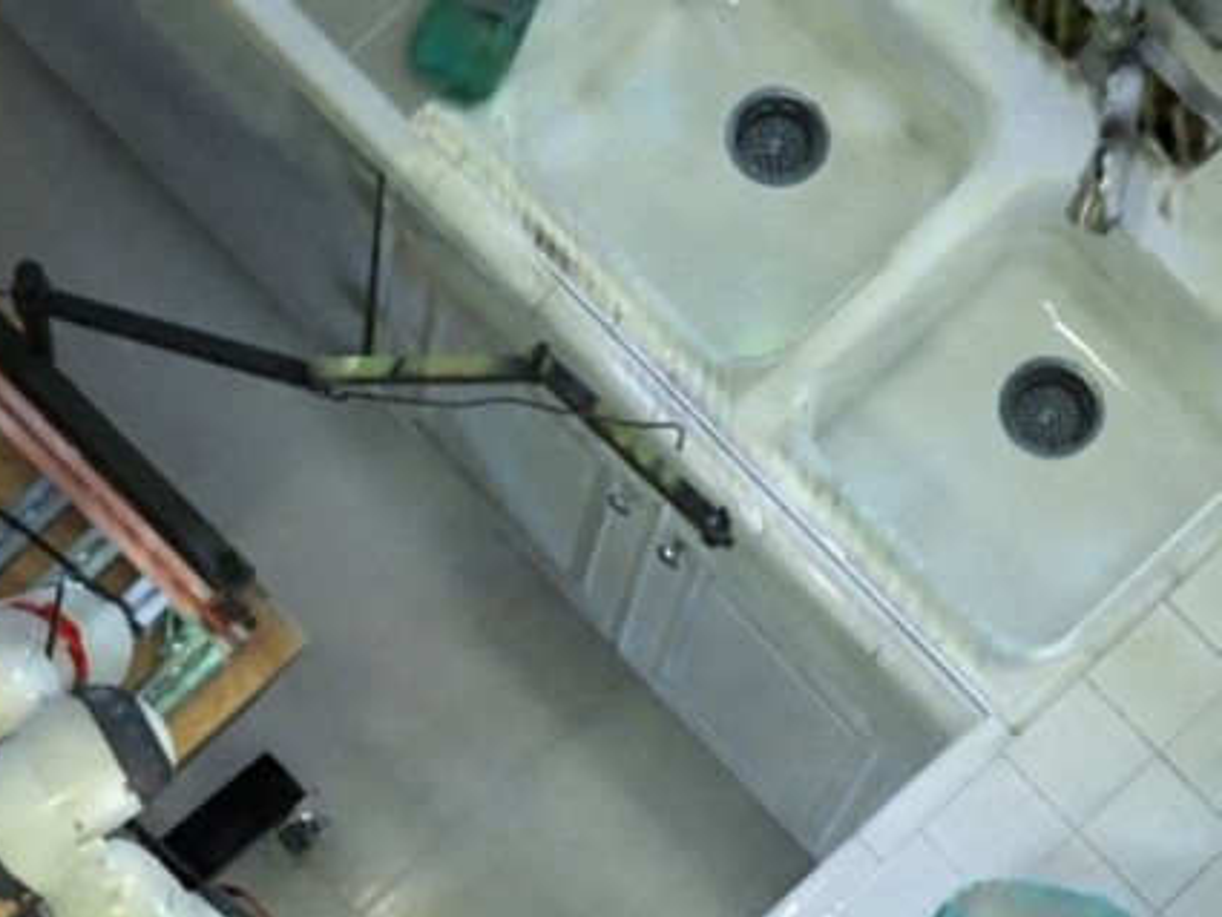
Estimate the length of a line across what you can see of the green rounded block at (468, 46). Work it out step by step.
Physical size ≈ 9.6 cm
Edge pixels: (414, 31), (508, 58)
Apparent size = √((508 − 414)² + (58 − 31)²) = 98 px
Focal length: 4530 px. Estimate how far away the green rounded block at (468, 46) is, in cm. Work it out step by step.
Depth = focal length × physical size / apparent size = 4530 × 9.6 / 98 = 443.8 cm
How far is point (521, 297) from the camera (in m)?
4.469
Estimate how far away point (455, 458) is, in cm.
522.0
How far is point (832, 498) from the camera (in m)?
4.422
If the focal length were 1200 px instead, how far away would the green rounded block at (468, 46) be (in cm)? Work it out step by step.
Depth = focal length × physical size / apparent size = 1200 × 9.6 / 98 = 117.6 cm
